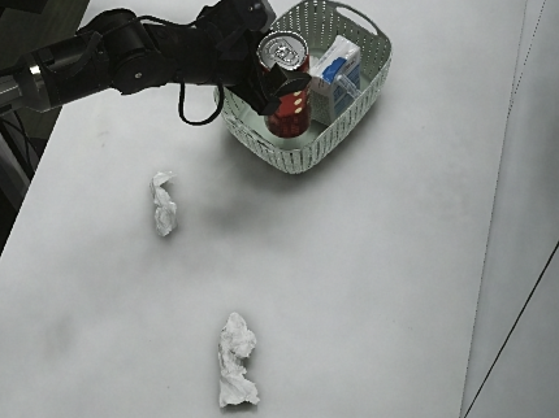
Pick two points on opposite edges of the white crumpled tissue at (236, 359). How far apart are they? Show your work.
True size ≈ 10.1 cm
Edge pixels: (234, 313), (239, 403)
Size in pixels = √((239 - 234)² + (403 - 313)²) = 90 px
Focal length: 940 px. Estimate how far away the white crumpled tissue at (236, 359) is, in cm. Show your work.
Depth = focal length · true size / size in pixels = 940 · 10.1 / 90 = 105.5 cm
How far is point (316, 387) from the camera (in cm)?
104.6
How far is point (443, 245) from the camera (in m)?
1.108
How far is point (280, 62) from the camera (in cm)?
100.6
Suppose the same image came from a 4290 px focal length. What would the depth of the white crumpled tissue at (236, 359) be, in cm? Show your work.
Depth = focal length · true size / size in pixels = 4290 · 10.1 / 90 = 481.4 cm
